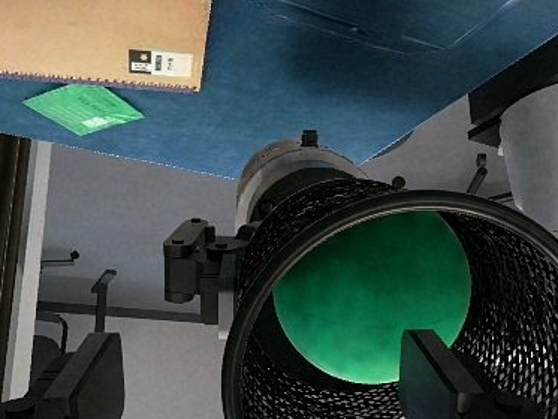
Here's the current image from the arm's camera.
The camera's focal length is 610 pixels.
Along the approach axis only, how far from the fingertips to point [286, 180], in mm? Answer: 167 mm
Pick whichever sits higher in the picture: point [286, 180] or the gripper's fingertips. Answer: point [286, 180]
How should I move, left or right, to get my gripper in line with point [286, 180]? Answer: right
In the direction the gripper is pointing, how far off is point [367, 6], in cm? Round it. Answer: 38 cm
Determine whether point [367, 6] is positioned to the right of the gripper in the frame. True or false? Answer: true
